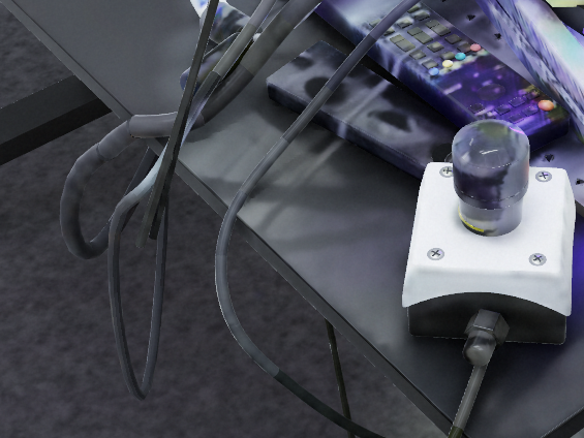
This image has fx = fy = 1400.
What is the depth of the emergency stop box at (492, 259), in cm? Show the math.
Real size ~ 11.5 cm
Edge pixels: (476, 365), (513, 125)
Apparent size = sqrt((513 - 476)**2 + (365 - 125)**2) = 243 px
Distance from the camera = focal length * real size / apparent size = 1400 * 11.5 / 243 = 66.3 cm
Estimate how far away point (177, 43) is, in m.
0.871
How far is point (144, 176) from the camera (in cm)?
107.4
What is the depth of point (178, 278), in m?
1.714
